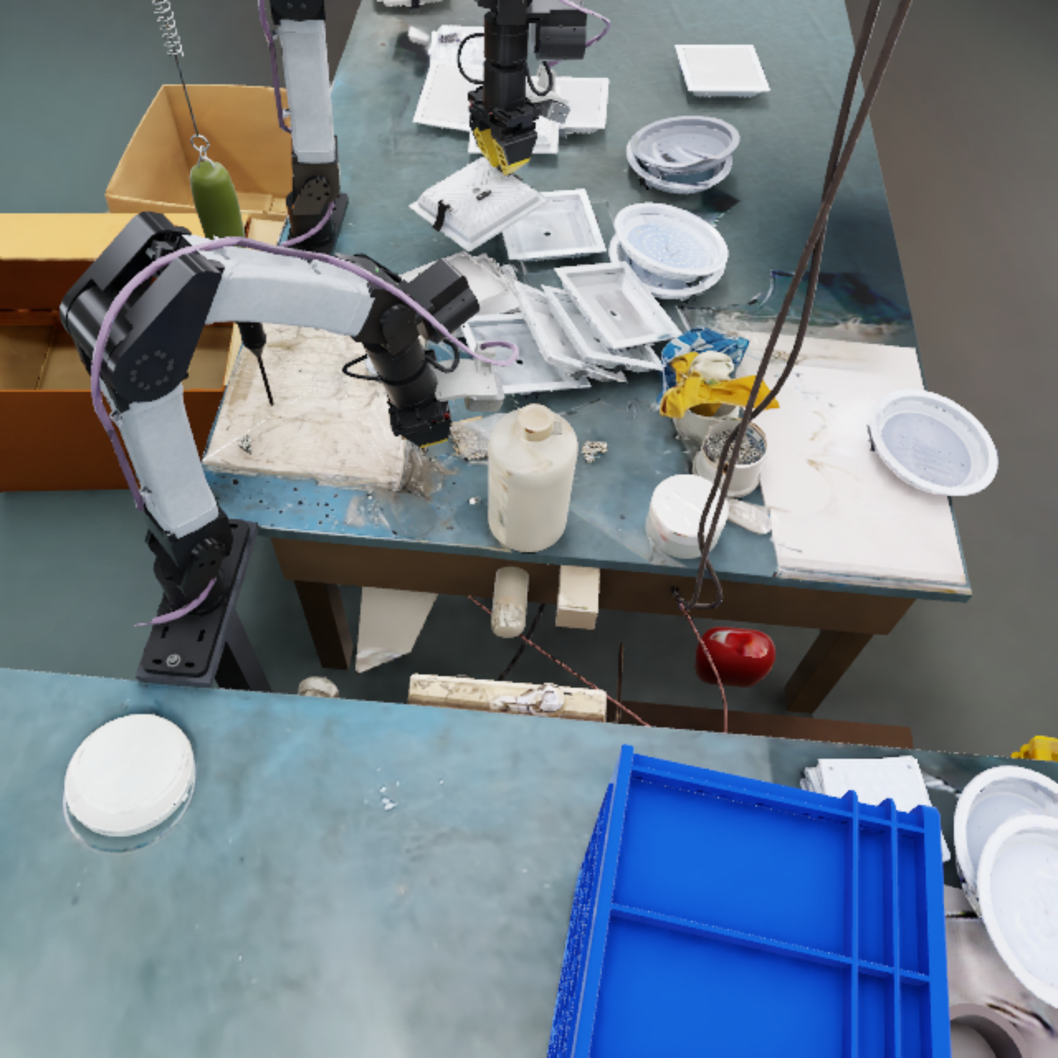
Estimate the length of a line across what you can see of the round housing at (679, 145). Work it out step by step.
Physical span ≈ 16.8 cm
Edges: (635, 154), (738, 135)
Apparent span = √((738 − 635)² + (154 − 135)²) = 105 px
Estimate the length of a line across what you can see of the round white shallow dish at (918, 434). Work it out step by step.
Physical span ≈ 17.3 cm
Edges: (874, 405), (990, 482)
Apparent span = √((990 − 874)² + (482 − 405)²) = 139 px
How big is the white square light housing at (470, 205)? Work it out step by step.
Physical span ≈ 14.9 cm
Edges: (434, 229), (518, 176)
Apparent span = √((518 − 434)² + (229 − 176)²) = 99 px
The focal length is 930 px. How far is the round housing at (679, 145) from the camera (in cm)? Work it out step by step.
Distance from the camera = focal length × physical span ÷ apparent span = 930 × 16.8 ÷ 105 = 148.8 cm
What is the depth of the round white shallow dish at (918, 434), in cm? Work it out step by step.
Distance from the camera = focal length × physical span ÷ apparent span = 930 × 17.3 ÷ 139 = 115.7 cm
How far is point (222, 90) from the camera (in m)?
1.963
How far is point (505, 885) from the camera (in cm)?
90.7
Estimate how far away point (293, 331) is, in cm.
128.5
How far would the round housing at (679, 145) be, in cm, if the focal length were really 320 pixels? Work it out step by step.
Distance from the camera = focal length × physical span ÷ apparent span = 320 × 16.8 ÷ 105 = 51.2 cm
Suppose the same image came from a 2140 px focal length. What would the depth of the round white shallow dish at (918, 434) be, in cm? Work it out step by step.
Distance from the camera = focal length × physical span ÷ apparent span = 2140 × 17.3 ÷ 139 = 266.3 cm
